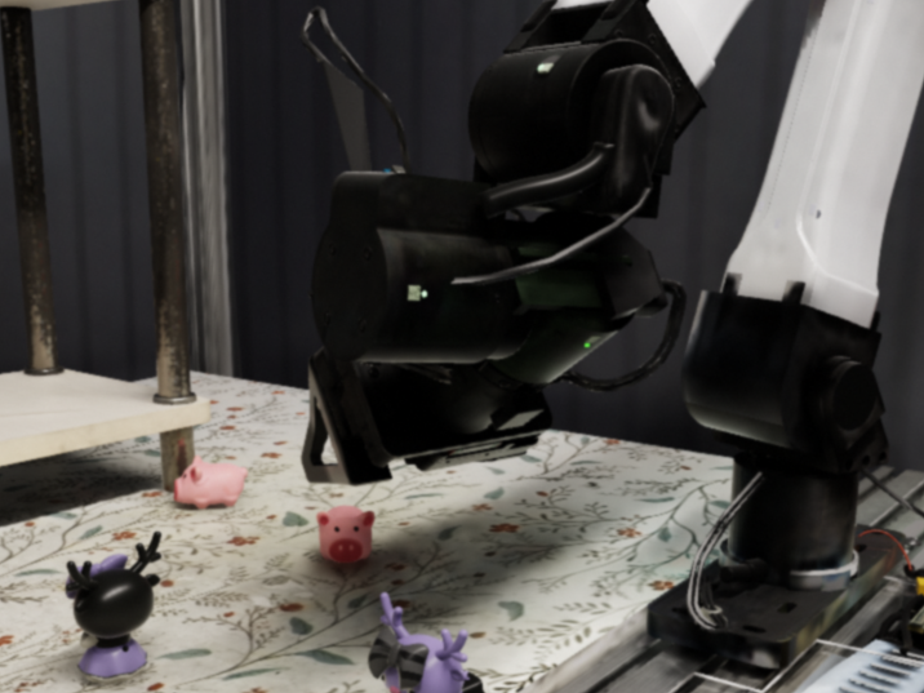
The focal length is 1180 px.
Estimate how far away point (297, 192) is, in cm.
120.2
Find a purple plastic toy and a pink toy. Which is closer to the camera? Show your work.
Purple plastic toy: pixel (440, 692), depth ≈ 47.1 cm
Pink toy: pixel (200, 483), depth ≈ 77.3 cm
Compare the depths: 47.1 < 77.3
Closer to the camera: purple plastic toy
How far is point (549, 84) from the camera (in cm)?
45.4
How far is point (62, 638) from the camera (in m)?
0.575
